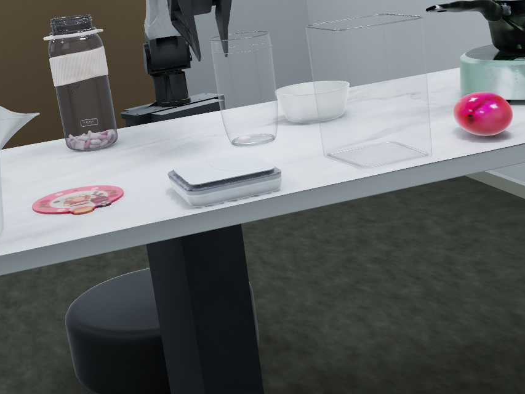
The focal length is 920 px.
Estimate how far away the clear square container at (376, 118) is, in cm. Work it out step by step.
True size ≈ 14.5 cm
Opposite edges: (315, 100), (427, 84)
Size in the image = √((427 - 315)² + (100 - 84)²) = 113 px
Distance from the camera = focal length · true size / size in the image = 920 · 14.5 / 113 = 118.1 cm
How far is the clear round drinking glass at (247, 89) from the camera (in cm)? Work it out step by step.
True size ≈ 17.2 cm
Opposite edges: (239, 32), (256, 145)
Size in the image = √((256 - 239)² + (145 - 32)²) = 114 px
Distance from the camera = focal length · true size / size in the image = 920 · 17.2 / 114 = 138.8 cm
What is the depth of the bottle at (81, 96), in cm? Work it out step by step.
True size ≈ 20.2 cm
Opposite edges: (70, 16), (89, 150)
Size in the image = √((89 - 70)² + (150 - 16)²) = 135 px
Distance from the camera = focal length · true size / size in the image = 920 · 20.2 / 135 = 137.7 cm
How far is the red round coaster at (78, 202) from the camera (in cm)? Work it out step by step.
True size ≈ 10.9 cm
Opposite edges: (32, 208), (123, 193)
Size in the image = √((123 - 32)² + (208 - 193)²) = 92 px
Distance from the camera = focal length · true size / size in the image = 920 · 10.9 / 92 = 109.0 cm
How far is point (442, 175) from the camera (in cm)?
112.6
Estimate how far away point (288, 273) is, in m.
2.86
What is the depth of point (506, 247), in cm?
285.7
